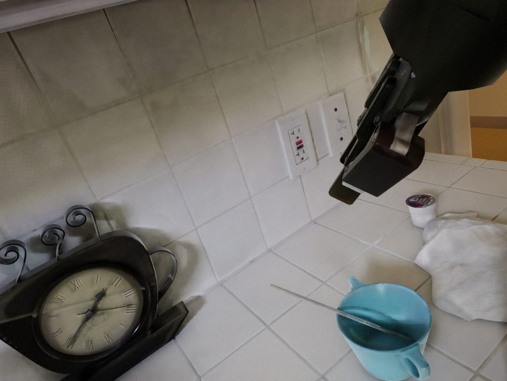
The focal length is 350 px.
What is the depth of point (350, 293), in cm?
42.0
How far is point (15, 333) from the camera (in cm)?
42.6
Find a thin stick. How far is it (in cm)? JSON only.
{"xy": [390, 332], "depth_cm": 38.7}
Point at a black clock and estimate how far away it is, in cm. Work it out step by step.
Pixel: (88, 323)
Endpoints: (46, 369), (120, 230)
Span in pixels = √((120 - 46)² + (369 - 230)²) = 157 px
True span ≈ 19.7 cm
Depth = focal length × true span / span in pixels = 350 × 19.7 / 157 = 43.9 cm
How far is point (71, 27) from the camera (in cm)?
43.3
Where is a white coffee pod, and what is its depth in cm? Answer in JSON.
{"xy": [417, 210], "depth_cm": 57.9}
